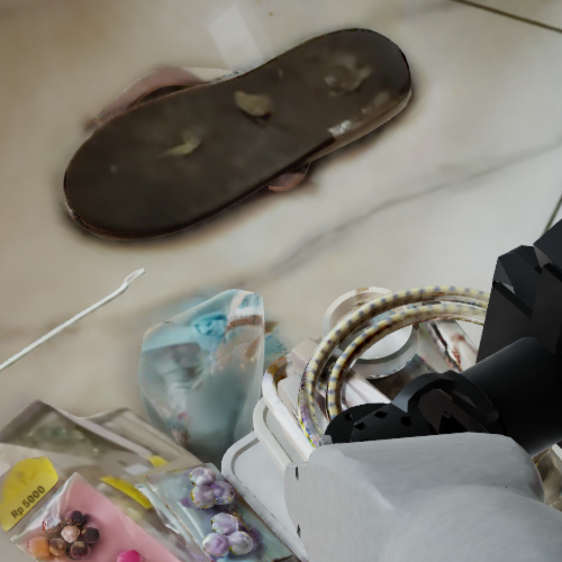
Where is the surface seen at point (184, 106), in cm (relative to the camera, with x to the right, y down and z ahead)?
(-6.8, -12.4, 198.7)

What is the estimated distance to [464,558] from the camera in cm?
115.4

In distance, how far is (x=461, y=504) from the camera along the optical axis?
1.22 metres

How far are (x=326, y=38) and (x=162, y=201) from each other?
185 millimetres

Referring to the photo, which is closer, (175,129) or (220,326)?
(220,326)

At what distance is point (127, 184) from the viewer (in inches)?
76.59

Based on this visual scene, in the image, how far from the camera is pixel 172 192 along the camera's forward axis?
6.362 ft

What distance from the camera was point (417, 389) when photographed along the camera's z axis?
1414 millimetres

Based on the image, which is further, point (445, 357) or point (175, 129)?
point (175, 129)

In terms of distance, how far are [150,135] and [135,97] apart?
0.05 meters

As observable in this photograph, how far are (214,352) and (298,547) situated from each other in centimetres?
13.9

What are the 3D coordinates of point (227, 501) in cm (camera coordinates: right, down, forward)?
(-3.3, 13.5, 171.4)

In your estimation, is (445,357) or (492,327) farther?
(445,357)

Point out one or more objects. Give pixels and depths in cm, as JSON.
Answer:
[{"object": "purple hair clip pack", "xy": [237, 547], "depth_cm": 169.1}, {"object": "dark flip flop", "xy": [212, 134], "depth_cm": 196.9}]

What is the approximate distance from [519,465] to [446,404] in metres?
0.16

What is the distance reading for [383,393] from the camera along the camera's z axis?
5.438 ft

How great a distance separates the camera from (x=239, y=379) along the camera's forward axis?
1773 millimetres

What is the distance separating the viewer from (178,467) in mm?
1742
